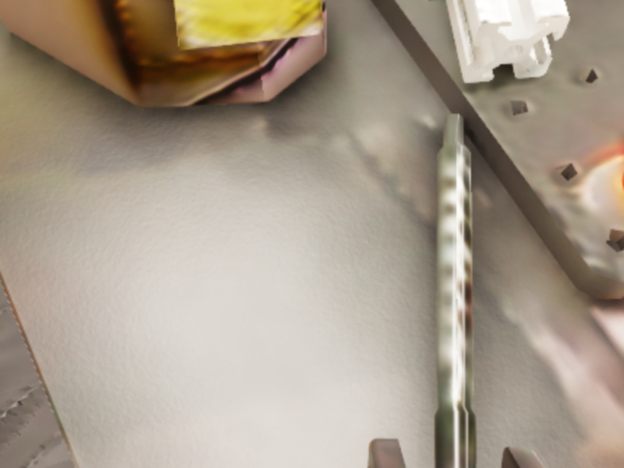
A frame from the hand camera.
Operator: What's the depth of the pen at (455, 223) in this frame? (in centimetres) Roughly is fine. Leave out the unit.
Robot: 21
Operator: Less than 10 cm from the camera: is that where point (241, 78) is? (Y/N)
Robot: N
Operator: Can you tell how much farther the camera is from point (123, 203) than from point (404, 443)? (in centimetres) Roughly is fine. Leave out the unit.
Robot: 4
